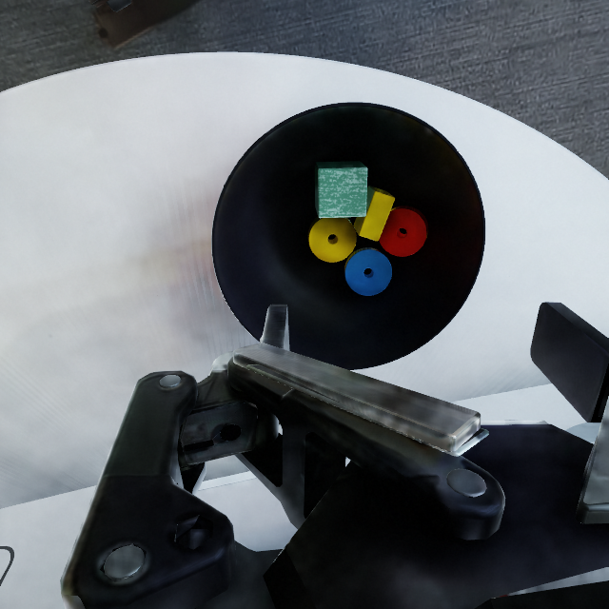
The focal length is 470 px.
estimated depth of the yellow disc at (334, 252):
35 cm.
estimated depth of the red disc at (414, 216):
33 cm.
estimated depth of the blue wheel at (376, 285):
35 cm.
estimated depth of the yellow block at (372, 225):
33 cm.
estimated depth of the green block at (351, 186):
31 cm.
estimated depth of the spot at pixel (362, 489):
8 cm.
